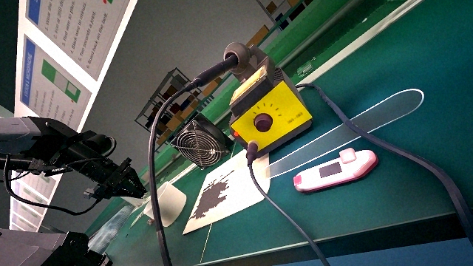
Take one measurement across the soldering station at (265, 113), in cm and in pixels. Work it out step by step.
Actual size ≈ 13.6 cm
Endpoints: (232, 135), (299, 92)
Size in pixels = √((299 - 232)² + (135 - 92)²) = 80 px
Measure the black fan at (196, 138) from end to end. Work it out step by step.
Actual size ≈ 12.6 cm
Endpoints: (184, 127), (220, 159)
Size in pixels = √((220 - 184)² + (159 - 127)²) = 48 px
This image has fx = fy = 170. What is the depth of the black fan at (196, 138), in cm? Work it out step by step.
Depth = focal length × actual size / size in pixels = 170 × 12.6 / 48 = 44.6 cm
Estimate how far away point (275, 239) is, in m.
0.183
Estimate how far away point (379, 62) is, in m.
0.250
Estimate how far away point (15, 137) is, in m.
0.322
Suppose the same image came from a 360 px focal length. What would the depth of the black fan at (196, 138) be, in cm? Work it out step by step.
Depth = focal length × actual size / size in pixels = 360 × 12.6 / 48 = 94.5 cm
